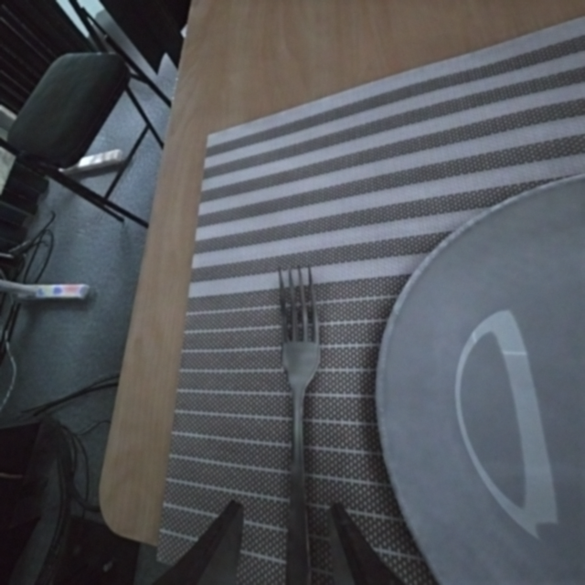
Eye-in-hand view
Tell me how far into the scene the silver fork located at (302, 371) sits, measured from the camera. Measure in metres.
roughly 0.135 m
Checking: how far is the point at (536, 217) from my camera right now? Measure in metres.
roughly 0.112 m
Of the point at (558, 83) and the point at (426, 325), which one is farther from the camera?
the point at (558, 83)
